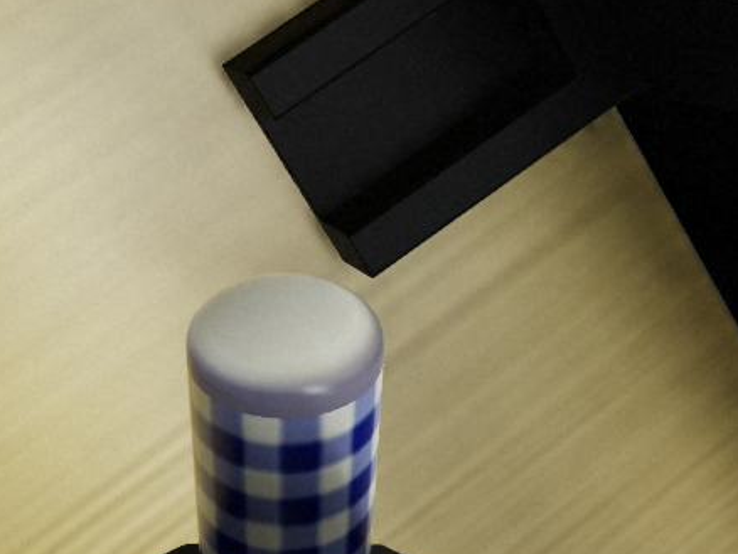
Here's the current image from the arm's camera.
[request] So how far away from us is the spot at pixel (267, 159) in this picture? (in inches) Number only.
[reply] 13.4
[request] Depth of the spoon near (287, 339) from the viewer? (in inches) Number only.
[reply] 4.5
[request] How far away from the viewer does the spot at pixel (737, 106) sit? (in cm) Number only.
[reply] 63.4
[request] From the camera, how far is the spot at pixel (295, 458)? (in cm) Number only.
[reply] 11.7
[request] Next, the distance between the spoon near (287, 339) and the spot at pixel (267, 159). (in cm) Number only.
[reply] 22.7
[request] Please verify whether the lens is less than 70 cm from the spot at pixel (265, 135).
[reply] yes
